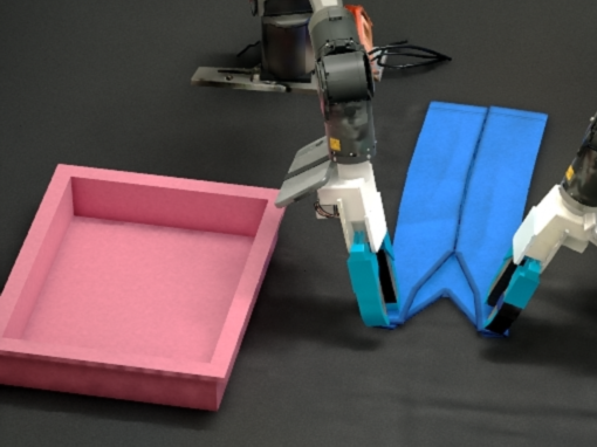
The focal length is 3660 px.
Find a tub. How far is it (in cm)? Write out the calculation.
Position in the image: (158, 328)
Opposite edges: (11, 270), (256, 301)
Size in the image = sqrt((256 - 11)^2 + (301 - 270)^2) = 247 px
Actual size ≈ 30.2 cm
Depth = focal length * actual size / size in the image = 3660 * 30.2 / 247 = 447.5 cm
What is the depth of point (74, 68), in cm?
485.6
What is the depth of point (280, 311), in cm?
446.3
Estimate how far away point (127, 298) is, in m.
4.47
